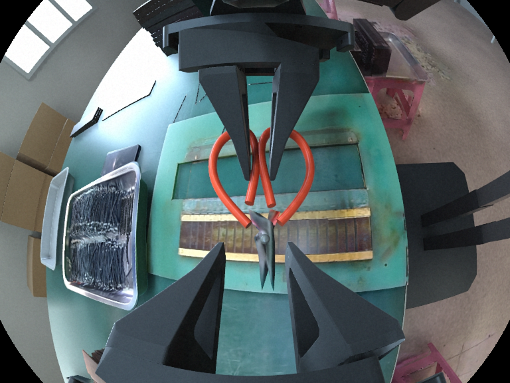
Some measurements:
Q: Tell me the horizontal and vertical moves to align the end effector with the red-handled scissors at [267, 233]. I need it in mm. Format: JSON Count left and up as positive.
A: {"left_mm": -8, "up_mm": 0}
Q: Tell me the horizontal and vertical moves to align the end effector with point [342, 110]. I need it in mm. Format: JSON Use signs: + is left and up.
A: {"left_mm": -139, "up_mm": 67}
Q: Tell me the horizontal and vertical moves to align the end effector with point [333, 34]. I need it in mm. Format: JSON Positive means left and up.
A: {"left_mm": -42, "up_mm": 120}
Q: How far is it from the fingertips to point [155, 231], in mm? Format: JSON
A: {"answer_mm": 264}
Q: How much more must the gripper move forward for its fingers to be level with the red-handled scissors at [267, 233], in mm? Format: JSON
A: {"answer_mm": 15}
